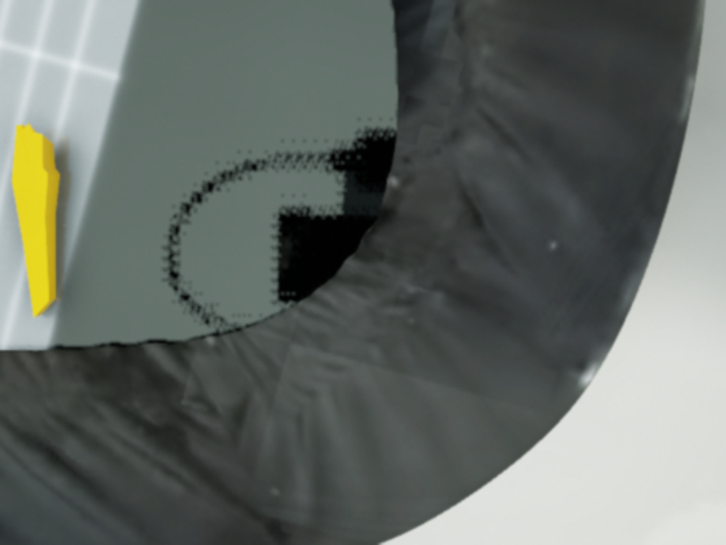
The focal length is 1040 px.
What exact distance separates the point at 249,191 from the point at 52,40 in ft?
0.288

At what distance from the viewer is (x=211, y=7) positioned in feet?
1.210

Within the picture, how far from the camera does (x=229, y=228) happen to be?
0.376 meters

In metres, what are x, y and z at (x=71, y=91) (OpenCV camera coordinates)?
(-0.104, -0.064, 0.372)

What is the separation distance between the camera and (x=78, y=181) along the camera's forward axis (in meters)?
0.375

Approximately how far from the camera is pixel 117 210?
375 millimetres

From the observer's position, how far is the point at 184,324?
379 millimetres

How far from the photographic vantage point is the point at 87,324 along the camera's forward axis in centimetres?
37.9

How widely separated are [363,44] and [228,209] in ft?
0.249

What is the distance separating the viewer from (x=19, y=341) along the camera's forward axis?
380mm

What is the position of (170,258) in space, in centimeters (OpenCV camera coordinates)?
(-7.0, -0.5, 37.7)

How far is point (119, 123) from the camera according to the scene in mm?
373

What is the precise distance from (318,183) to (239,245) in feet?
0.120

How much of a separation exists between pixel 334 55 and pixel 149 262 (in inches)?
3.93

